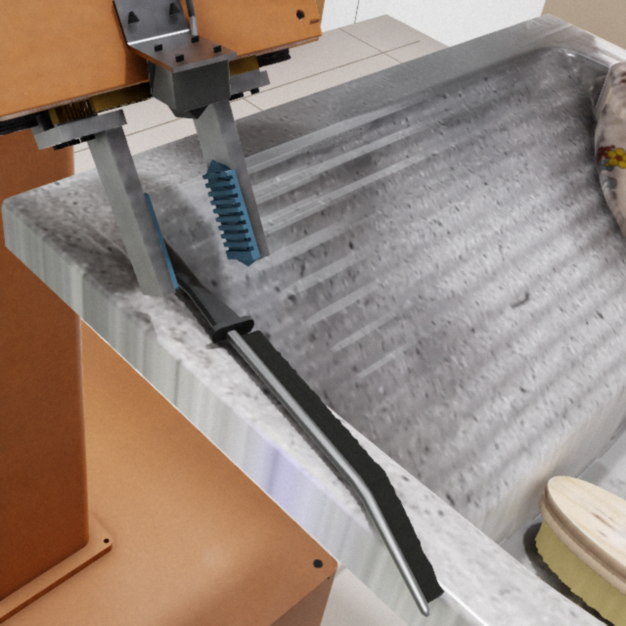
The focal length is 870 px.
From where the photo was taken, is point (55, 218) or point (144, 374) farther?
point (55, 218)

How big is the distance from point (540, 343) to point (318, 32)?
0.855 ft

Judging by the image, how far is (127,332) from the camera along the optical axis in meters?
0.396

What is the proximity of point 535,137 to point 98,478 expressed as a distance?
0.726 metres

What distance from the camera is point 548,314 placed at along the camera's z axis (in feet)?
1.853

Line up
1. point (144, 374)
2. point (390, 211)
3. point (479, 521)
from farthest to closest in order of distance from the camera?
point (390, 211) > point (479, 521) > point (144, 374)

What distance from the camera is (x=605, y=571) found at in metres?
0.483

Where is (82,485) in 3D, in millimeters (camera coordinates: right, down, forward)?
(-249, 187, 942)

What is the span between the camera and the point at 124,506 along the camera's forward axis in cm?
108.0

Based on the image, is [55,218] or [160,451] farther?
[160,451]

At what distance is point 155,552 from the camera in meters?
1.039

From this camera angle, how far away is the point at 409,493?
33.7 centimetres

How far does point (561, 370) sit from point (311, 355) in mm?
180

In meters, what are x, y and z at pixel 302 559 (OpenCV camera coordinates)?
(-0.013, 0.301, 1.060)

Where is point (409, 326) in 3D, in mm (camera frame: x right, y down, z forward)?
(56, 8, 504)

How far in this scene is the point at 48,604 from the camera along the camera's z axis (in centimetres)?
97.0

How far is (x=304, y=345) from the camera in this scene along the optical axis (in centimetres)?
46.4

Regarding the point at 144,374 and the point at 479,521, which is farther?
the point at 479,521

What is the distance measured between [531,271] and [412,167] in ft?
0.343

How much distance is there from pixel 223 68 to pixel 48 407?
57.3cm

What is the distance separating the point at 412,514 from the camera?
0.330 metres

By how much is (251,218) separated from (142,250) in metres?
0.051

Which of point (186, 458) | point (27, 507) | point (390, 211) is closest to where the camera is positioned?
point (390, 211)
